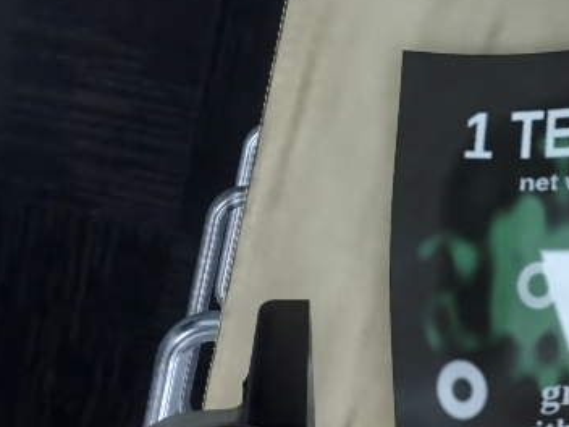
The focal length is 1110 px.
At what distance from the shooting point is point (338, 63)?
172 millimetres

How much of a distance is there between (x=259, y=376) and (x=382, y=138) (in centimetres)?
5.4

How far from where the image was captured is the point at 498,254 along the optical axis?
174mm

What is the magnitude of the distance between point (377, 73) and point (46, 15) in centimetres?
92.6

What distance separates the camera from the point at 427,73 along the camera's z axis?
6.66 inches

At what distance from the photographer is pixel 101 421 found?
115.5cm

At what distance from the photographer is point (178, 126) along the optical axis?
1071 millimetres

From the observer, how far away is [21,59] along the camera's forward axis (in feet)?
3.491

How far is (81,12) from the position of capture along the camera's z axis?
1049 mm

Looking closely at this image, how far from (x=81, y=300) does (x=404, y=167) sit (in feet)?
3.208

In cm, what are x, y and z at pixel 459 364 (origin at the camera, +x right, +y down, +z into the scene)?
(2.9, 2.4, 18.1)

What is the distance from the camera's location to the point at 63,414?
115.6cm

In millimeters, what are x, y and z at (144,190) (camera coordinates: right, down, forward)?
(-133, -23, 1089)

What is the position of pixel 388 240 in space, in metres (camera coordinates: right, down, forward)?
(0.017, 0.004, 0.178)

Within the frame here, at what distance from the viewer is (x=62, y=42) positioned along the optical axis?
105.7 centimetres
